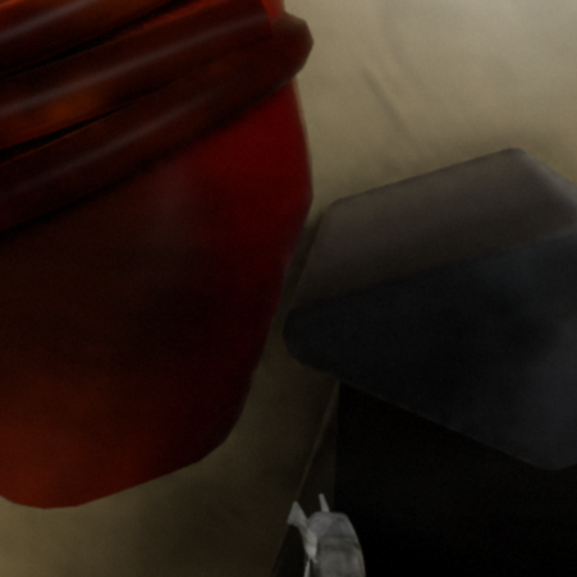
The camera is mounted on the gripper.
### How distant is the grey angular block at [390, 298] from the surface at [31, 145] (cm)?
~6.0 cm.

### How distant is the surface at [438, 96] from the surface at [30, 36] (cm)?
~14.4 cm.

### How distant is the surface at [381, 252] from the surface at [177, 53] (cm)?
~7.3 cm.

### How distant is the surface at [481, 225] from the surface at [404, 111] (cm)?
~7.4 cm.

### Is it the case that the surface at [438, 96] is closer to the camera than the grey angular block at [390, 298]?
Nope.

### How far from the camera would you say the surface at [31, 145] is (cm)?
~9.1 cm.

